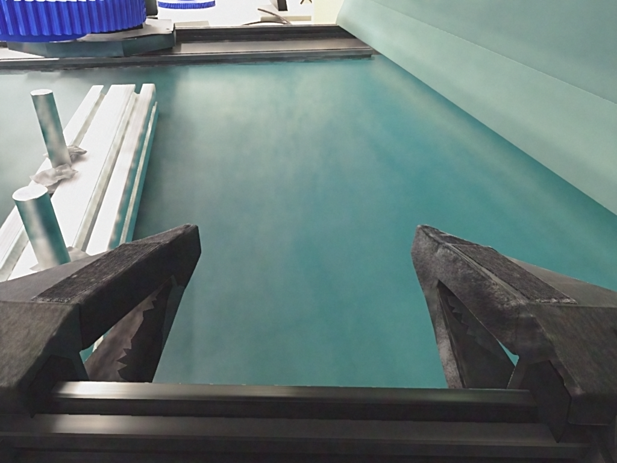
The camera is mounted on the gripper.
Input: If I drew a straight line from point (1, 273) to point (448, 298), how long would it be? (Unit: cm)
Output: It comes to 21.4 centimeters.
Input: If I drew a straight line from point (432, 218) to point (373, 294), how long would it be? (Unit: cm)
Output: It comes to 9.5 centimeters.
Input: If I drew a straight line from point (271, 358) to point (312, 143), how long would it be? (Unit: cm)
Output: It comes to 25.7 centimeters.
Input: Can you tell how far point (432, 218) is from the camera? (Unit: cm)
Output: It's 32.3 centimeters away.
Input: At what distance from the camera does point (1, 273) appear? (Unit: cm)
Output: Maybe 23.0 centimeters.
Input: Less than 90 centimeters from the camera: is that where point (312, 143) is? Answer yes or no.
Output: Yes
Input: How much larger is the depth of point (384, 167) than that of point (271, 358)? (Unit: cm)
Output: Just about 17.4 centimeters.
